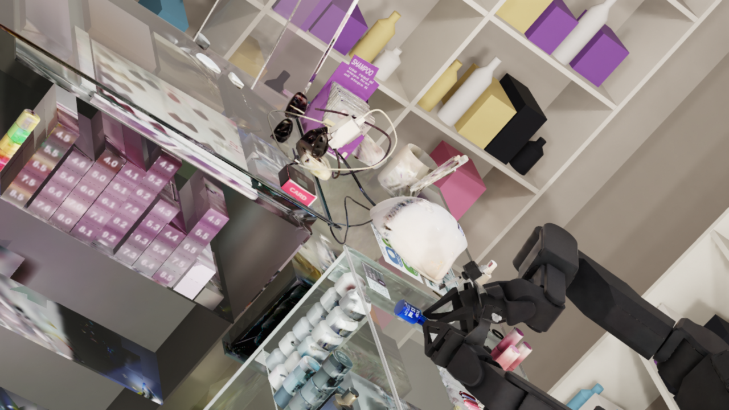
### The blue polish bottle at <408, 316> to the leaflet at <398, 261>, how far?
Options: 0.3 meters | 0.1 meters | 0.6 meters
0.3 meters

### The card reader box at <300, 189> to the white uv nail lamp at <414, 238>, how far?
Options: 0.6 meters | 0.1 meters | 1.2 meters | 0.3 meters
0.3 meters

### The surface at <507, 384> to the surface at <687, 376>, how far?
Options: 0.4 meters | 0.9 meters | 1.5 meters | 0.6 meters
0.6 meters

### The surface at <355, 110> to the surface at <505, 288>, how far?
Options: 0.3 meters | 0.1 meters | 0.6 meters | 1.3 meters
0.6 meters

